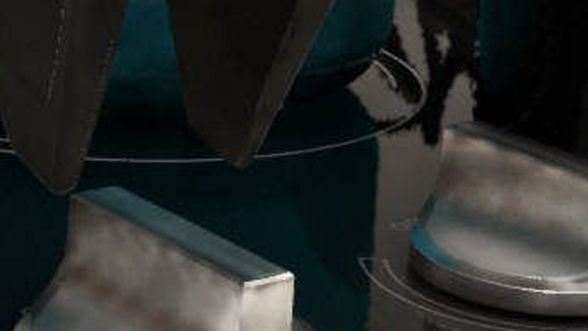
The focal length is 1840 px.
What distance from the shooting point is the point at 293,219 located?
31.8 cm

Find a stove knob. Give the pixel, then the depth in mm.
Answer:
(122, 285), 250 mm

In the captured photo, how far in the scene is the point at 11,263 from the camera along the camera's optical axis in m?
0.288

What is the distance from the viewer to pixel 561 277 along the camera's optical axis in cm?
28.2

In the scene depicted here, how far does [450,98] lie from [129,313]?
0.558 ft

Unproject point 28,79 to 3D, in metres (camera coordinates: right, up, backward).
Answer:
(-0.033, 0.011, -0.233)

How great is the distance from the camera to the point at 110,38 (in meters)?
0.223

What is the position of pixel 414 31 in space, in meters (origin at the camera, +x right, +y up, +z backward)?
(0.030, 0.034, -0.464)

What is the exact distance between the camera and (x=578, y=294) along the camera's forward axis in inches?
11.04

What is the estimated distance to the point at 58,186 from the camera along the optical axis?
0.234 m

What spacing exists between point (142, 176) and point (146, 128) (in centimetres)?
3.0

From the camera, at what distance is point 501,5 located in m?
0.328

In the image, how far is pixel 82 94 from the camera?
22.6 cm

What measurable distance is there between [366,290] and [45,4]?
0.276ft

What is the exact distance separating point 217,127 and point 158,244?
0.070 feet
